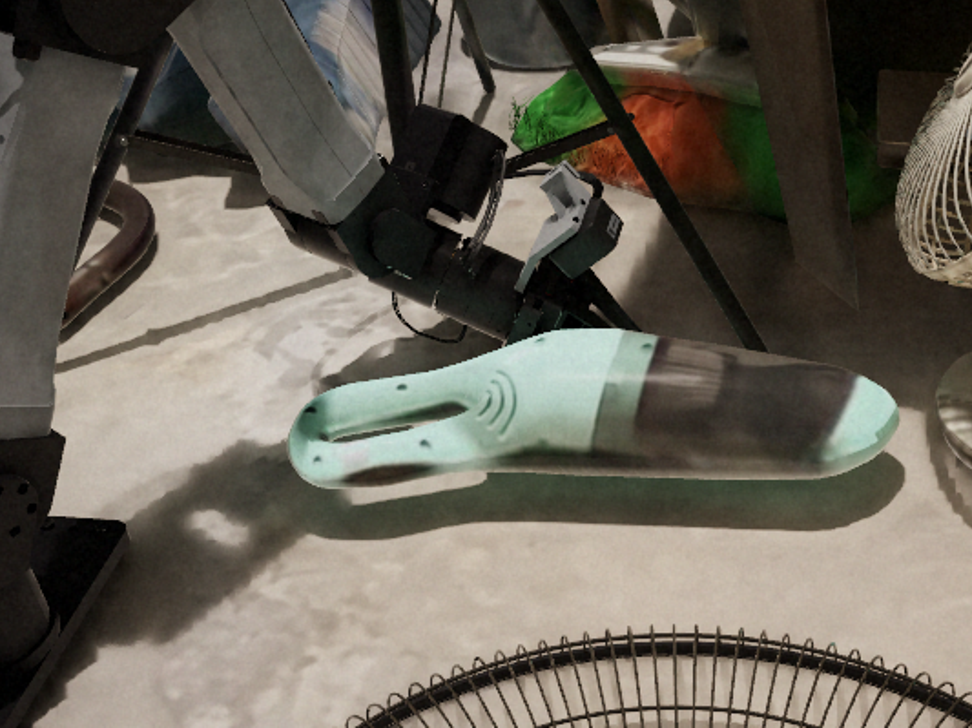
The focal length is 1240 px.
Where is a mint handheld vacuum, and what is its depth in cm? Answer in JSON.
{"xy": [699, 431], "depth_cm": 71.7}
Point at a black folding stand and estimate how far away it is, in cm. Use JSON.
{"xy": [630, 134], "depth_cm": 81.7}
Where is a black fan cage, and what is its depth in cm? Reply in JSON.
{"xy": [628, 648], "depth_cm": 66.9}
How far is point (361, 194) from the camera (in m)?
0.756
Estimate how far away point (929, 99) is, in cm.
90.2
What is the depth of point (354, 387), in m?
0.789
